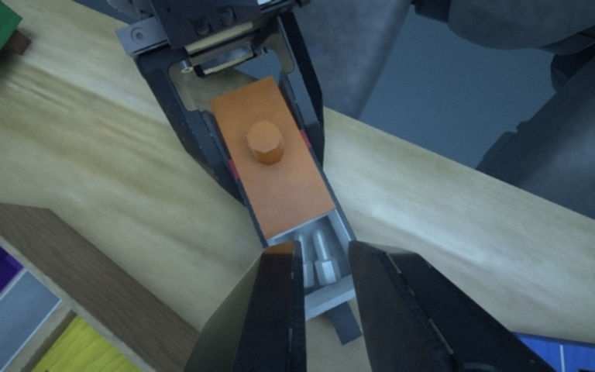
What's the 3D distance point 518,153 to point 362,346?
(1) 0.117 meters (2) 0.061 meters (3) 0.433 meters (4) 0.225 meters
(4) 0.225 meters
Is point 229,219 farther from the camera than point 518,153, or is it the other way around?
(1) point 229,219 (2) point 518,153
(2) point 518,153
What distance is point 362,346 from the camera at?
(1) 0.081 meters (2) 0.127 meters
(2) 0.127 meters
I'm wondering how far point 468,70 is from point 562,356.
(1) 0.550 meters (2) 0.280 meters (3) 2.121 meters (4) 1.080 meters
(4) 1.080 meters
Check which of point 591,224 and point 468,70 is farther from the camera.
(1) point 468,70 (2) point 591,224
(1) point 468,70
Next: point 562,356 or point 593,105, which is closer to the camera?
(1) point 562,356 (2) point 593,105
(1) point 562,356
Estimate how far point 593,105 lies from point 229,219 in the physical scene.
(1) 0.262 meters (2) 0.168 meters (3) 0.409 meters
(1) 0.262 meters
